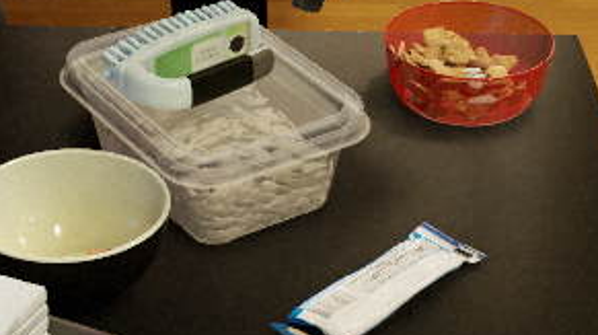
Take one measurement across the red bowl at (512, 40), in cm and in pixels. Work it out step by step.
Actual span ≈ 10.9 cm
Opposite edges: (388, 62), (548, 62)
Span in the image = 548 - 388 = 160 px
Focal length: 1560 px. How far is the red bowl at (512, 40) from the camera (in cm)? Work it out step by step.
Depth = focal length × actual span / span in the image = 1560 × 10.9 / 160 = 106.3 cm
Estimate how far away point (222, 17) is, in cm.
97.2
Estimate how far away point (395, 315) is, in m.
0.900
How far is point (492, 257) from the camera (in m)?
0.950
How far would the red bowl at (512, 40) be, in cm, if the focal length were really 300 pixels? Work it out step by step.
Depth = focal length × actual span / span in the image = 300 × 10.9 / 160 = 20.4 cm
